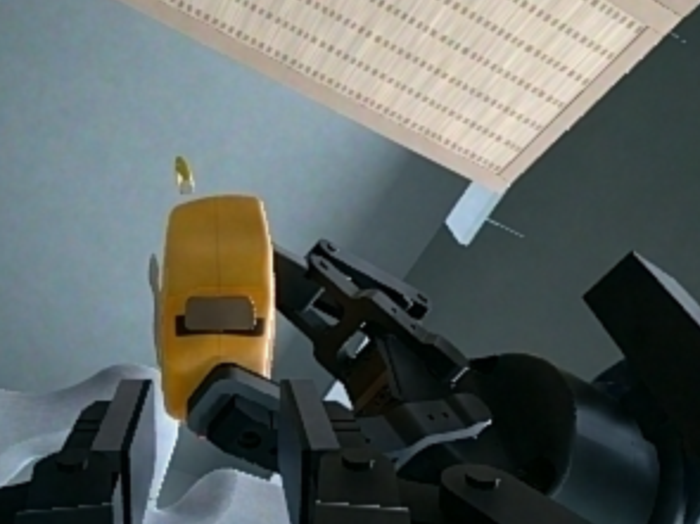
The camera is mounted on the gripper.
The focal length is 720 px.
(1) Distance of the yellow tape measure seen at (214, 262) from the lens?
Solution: About 18.3 cm.
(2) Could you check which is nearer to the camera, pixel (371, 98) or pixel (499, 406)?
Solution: It looks like pixel (499, 406) is nearer.
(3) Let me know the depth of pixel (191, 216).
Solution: I'd say 21.8 cm.
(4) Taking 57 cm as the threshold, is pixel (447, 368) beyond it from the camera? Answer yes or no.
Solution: No.
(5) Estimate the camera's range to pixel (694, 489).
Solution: I'd estimate 25.5 cm.
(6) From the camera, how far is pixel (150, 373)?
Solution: Pixel (150, 373) sits about 71.4 cm away.
